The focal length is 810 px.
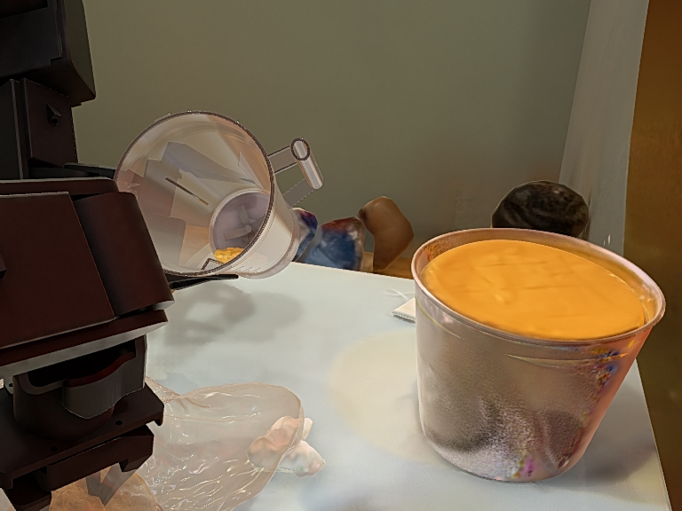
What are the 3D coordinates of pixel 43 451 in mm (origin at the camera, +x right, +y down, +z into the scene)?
(-167, 110, 451)

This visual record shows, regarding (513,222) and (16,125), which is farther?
(513,222)

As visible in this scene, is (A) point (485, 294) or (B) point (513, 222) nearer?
(A) point (485, 294)

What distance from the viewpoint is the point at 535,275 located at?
0.68 metres

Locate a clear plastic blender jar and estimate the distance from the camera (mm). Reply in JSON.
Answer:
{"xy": [196, 175], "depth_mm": 747}

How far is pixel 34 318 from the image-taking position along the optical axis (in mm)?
319

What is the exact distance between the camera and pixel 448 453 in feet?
2.22

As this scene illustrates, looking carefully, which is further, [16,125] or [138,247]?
[16,125]

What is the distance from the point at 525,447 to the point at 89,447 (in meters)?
0.34

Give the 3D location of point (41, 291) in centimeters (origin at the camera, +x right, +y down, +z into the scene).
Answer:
(-12.1, 1.5, 32.6)

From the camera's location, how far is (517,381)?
0.60 metres

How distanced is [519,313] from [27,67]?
1.929 feet

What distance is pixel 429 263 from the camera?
0.70m

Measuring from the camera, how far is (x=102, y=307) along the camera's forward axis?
35.0 cm

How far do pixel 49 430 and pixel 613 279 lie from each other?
1.545ft

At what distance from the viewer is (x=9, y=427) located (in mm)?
461

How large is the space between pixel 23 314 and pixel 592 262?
55.1 cm

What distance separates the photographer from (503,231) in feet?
2.50
